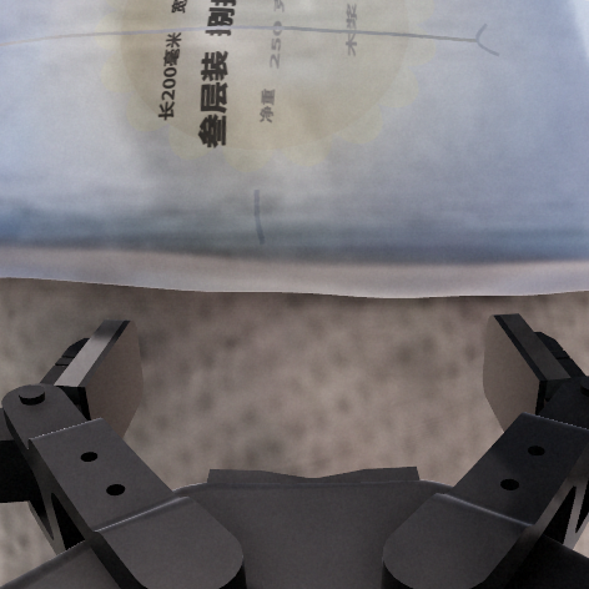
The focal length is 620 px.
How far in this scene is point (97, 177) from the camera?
5.14 inches

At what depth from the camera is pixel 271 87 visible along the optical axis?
5.20 inches

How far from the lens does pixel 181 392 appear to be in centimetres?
18.7

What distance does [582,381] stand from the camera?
105 mm

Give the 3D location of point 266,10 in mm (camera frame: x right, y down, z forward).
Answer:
(-7, -66, 135)

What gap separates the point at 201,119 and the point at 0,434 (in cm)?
7.8

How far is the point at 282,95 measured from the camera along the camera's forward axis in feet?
0.433

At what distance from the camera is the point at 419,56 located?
13.3 cm

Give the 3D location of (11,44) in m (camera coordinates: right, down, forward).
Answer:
(-0.072, -0.060, 0.137)

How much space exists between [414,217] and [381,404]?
0.076 m

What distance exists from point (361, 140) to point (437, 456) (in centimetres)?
10.3

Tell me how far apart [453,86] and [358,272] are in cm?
4.8

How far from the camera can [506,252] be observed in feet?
0.430

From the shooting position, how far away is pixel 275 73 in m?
0.133

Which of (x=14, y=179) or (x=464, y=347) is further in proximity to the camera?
(x=464, y=347)
